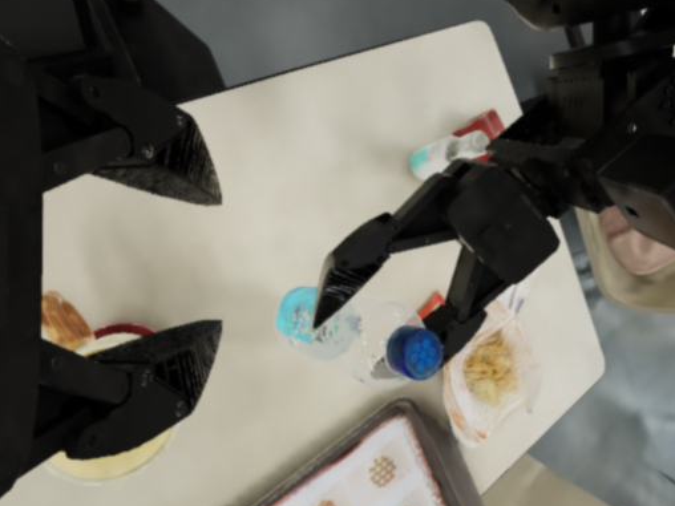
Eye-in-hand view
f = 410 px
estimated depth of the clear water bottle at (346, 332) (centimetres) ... 26.7
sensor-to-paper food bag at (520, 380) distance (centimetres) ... 53.1
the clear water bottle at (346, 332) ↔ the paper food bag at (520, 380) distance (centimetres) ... 36.8
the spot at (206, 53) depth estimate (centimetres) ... 86.4
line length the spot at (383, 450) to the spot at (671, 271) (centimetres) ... 122.8
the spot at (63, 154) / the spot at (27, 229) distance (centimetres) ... 3.3
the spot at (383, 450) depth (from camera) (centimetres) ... 48.6
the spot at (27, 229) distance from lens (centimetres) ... 7.3
